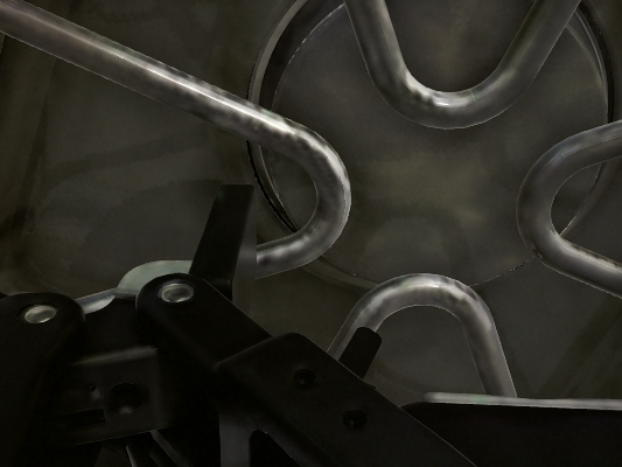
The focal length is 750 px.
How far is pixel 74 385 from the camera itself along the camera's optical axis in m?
0.106

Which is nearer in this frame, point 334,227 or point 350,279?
point 334,227

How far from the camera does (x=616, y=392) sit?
0.240 meters

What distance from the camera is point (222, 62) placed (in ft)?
0.656

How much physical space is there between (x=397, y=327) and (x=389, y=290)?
0.076 metres

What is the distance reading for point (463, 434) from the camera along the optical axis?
9.0 cm

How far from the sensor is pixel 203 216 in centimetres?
22.4

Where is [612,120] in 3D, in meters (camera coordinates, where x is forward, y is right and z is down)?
(0.198, 0.080, -0.030)

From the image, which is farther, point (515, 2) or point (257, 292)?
point (257, 292)

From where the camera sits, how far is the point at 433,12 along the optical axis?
0.161m

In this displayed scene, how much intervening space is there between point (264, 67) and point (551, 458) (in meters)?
0.134

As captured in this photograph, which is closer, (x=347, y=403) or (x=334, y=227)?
(x=347, y=403)

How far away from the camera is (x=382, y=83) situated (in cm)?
14.5

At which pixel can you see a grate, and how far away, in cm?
(166, 81), 14.5 cm

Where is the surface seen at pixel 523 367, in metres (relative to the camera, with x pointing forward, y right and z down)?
(0.249, 0.071, 0.045)

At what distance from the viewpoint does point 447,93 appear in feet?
0.487

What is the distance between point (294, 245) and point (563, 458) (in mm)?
85

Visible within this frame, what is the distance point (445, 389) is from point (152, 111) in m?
0.134
